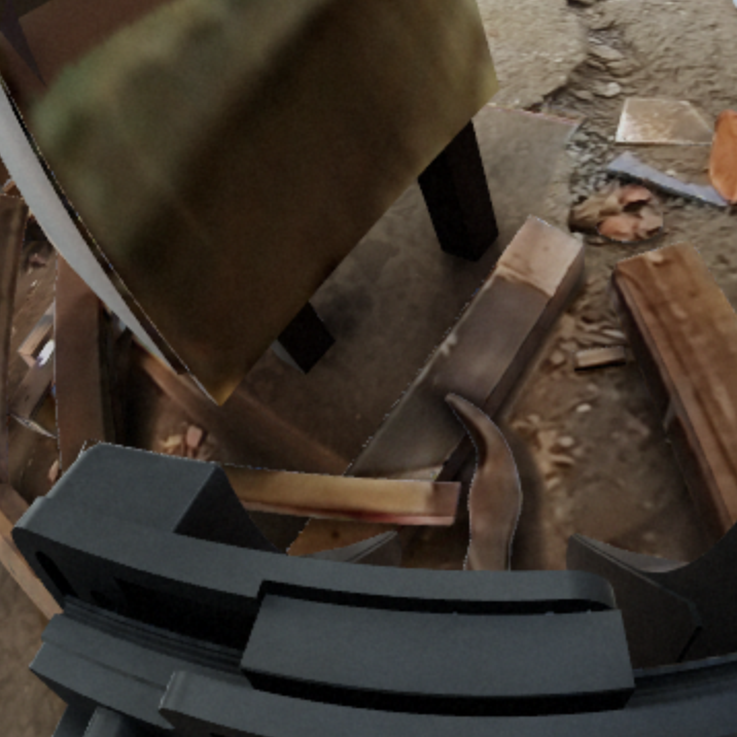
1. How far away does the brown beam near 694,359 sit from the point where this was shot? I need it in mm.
270 millimeters
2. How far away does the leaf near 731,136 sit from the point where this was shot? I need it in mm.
408 millimeters
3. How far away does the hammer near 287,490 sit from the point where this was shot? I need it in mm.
314 millimeters
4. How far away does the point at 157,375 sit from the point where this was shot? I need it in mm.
504 millimeters
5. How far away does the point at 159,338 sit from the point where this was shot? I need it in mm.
236 millimeters
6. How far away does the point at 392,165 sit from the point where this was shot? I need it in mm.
293 millimeters
